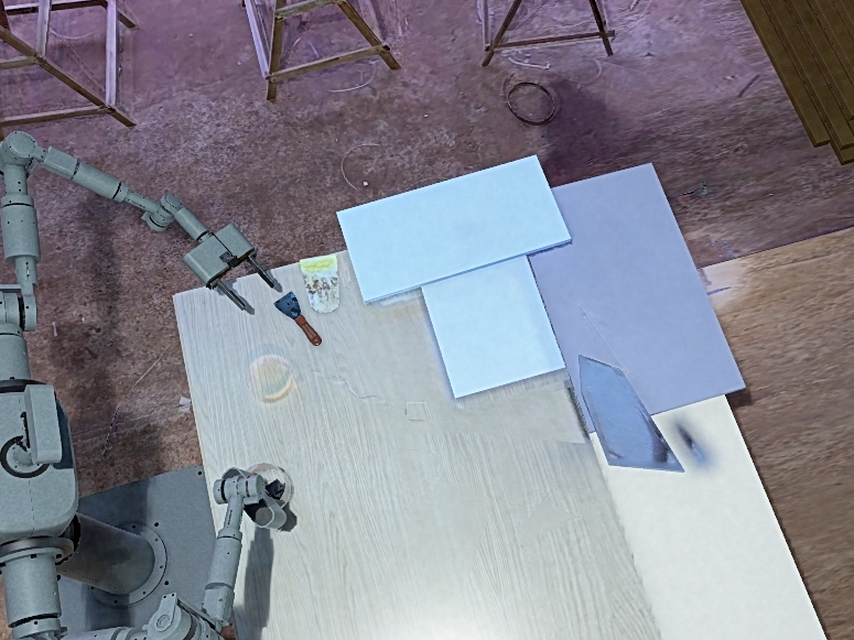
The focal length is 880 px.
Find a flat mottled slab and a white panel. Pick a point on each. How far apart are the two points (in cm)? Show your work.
Flat mottled slab: at (326, 300), depth: about 238.4 cm
White panel: at (402, 234), depth: about 242.4 cm
Offset in the image plane: about 27.3 cm
Depth offset = 242.4 - 238.4 = 4.0 cm
Total distance = sqrt(offset in the image plane^2 + depth offset^2) = sqrt(27.3^2 + 4.0^2) = 27.6 cm
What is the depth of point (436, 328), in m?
2.341
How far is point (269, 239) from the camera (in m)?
3.648
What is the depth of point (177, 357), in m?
3.453
